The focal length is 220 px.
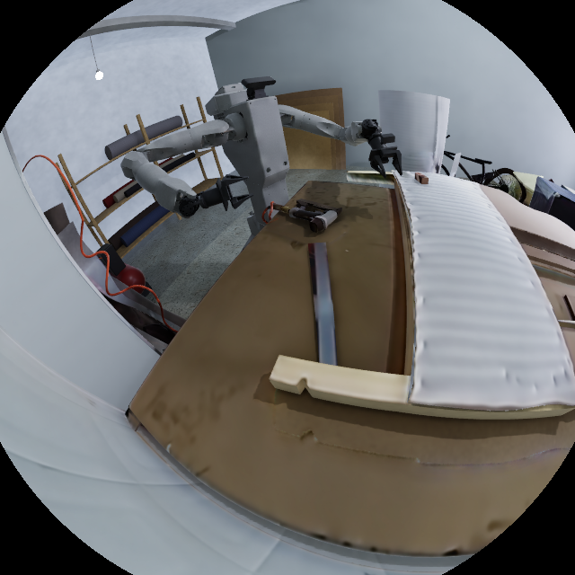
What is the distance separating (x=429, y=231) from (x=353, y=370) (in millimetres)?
459

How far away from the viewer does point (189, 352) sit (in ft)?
1.633

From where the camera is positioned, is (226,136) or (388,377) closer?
(388,377)

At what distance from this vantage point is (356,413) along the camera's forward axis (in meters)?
0.349

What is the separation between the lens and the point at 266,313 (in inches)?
21.28

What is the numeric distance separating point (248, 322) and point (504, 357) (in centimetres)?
57.1

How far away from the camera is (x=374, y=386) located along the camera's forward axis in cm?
32.3

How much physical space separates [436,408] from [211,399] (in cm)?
42.3

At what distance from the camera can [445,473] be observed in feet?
0.737

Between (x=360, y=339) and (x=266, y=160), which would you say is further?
(x=266, y=160)

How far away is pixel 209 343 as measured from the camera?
50.7 cm

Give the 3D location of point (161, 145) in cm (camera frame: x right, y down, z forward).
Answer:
(-55.4, -62.2, 74.2)

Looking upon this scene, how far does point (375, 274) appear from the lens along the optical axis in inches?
22.33

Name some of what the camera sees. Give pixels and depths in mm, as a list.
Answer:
- gray metal strip (321,270): 600 mm

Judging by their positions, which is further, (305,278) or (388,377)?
(305,278)

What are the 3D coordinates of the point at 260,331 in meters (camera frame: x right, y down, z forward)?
(-0.063, 0.100, 0.508)

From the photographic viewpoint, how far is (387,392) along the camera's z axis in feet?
1.021

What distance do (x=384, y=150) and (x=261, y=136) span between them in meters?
0.614
